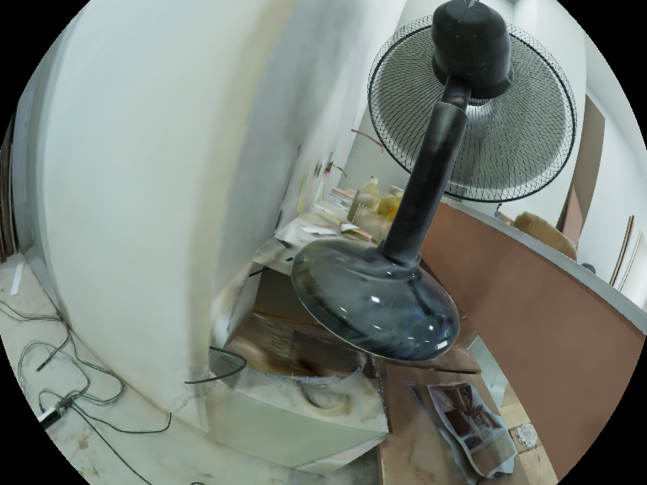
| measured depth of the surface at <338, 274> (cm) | 29.8 |
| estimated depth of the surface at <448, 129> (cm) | 24.2 |
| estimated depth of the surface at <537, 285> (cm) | 24.3 |
